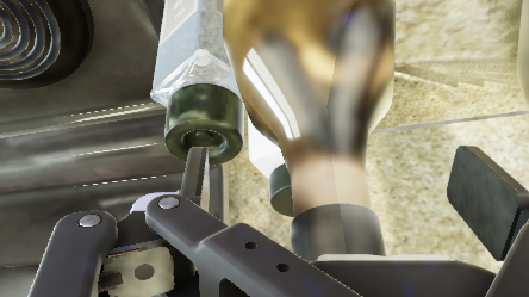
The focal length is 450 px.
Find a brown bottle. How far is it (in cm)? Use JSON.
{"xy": [287, 19], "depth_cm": 17.3}
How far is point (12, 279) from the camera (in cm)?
42.0
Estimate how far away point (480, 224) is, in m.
0.142
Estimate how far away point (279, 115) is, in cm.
17.5
